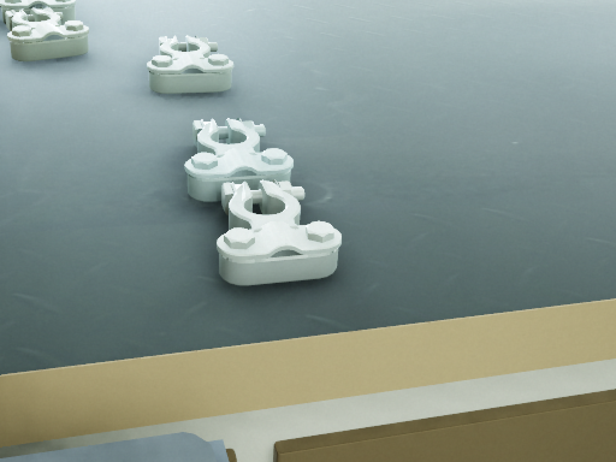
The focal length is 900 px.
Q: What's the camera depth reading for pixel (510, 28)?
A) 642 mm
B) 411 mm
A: A
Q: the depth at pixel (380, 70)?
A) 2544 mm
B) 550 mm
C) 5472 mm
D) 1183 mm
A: B
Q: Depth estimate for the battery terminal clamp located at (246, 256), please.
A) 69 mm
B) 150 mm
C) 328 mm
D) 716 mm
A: C
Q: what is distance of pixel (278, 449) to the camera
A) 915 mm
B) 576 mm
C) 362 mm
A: C
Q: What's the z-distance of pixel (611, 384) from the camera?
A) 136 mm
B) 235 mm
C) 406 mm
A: C
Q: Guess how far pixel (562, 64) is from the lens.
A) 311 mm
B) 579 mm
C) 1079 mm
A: B
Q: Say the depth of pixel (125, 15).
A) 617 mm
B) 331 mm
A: A
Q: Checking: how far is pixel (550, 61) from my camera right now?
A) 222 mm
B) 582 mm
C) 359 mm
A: B
